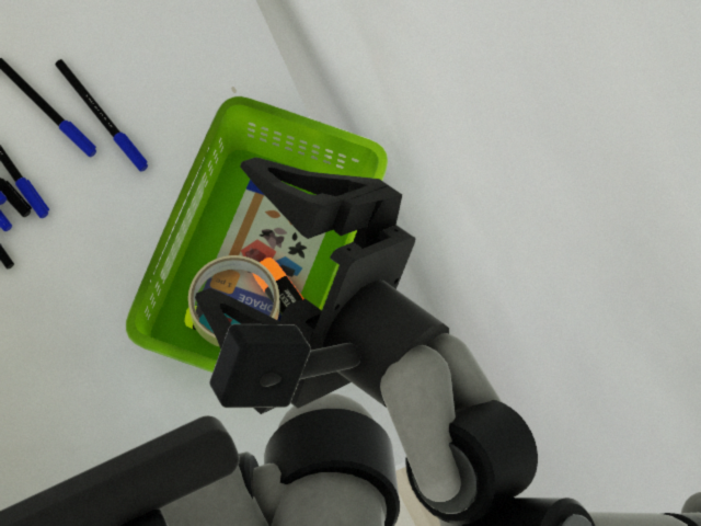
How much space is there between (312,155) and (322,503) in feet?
2.13

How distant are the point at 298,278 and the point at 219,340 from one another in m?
0.82

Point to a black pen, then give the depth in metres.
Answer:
[27, 89], 2.100 metres

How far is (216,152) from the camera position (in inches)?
80.08

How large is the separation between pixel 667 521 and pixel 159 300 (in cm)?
86.0

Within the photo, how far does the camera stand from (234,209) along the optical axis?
6.757ft

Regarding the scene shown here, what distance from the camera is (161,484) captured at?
51.89 inches

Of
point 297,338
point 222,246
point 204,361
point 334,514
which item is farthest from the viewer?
point 222,246

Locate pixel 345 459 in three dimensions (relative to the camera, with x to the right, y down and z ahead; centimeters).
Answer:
(-0.3, 13.9, 148.0)

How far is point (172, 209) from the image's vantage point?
1.98 m

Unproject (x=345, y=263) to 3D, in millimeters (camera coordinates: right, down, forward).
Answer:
(-3, 0, 1130)

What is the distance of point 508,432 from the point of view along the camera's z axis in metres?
1.14

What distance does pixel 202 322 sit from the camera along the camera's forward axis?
1.97m

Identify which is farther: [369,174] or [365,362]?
[369,174]

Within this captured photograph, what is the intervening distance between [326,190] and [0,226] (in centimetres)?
92.0

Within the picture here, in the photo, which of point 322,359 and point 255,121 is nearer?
point 322,359

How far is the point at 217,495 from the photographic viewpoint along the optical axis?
145.8 cm

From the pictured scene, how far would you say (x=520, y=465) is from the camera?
1139mm
